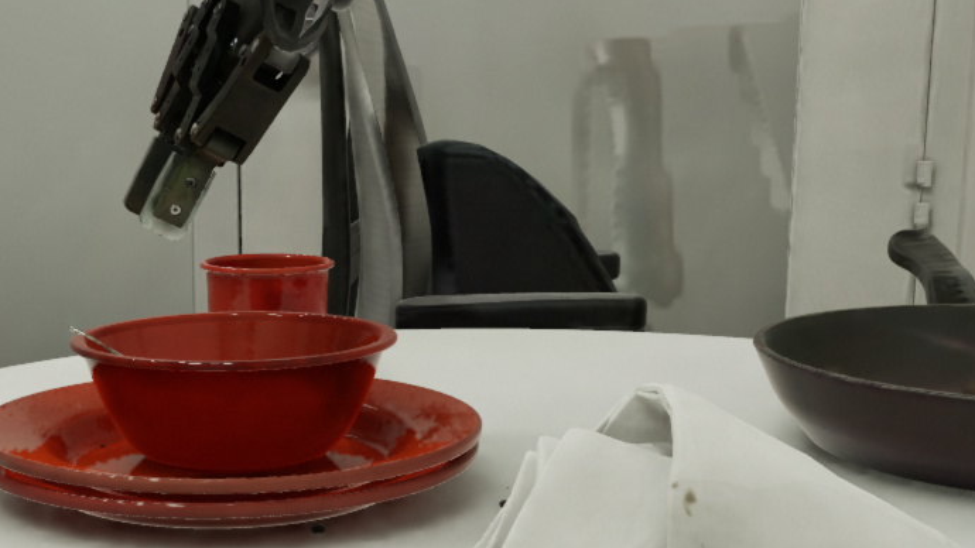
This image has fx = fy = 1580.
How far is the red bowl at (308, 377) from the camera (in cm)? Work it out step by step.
Actual size ~ 13.3 cm
Edge pixels: (97, 391), (368, 391)
Size in pixels = 368 - 97 = 271 px
Distance from the camera = focal length * actual size / size in pixels = 1580 * 13.3 / 271 = 77.5 cm
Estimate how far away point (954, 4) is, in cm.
207.4
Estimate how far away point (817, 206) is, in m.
2.146
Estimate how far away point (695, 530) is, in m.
0.405
